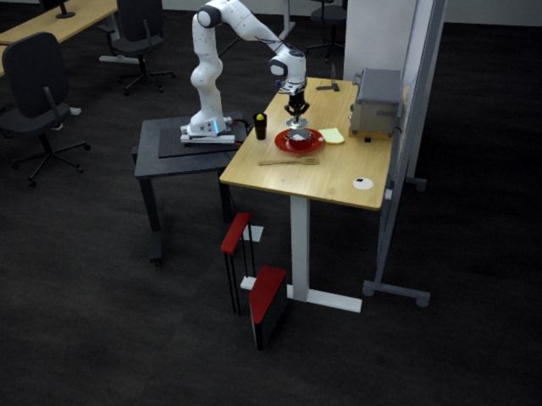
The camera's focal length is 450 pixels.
Measured point to point, point 306,392 and the bread slice located at 334,137 are 4.2 ft apart.
From the viewpoint of this photo, the silver metal pot located at 302,132 is 7.8 ft away.
A straight line from the silver metal pot located at 302,132 to the grey toaster oven located at 388,99 would be 1.5 ft long.
The distance between the lens and the wooden utensil located at 312,161 is 7.3 ft.
Of point 272,242 and the black cup located at 262,123, nearest the camera position is the black cup located at 262,123.
Seen from the camera, the bread slice located at 334,137 lies at a depth of 7.7 ft.
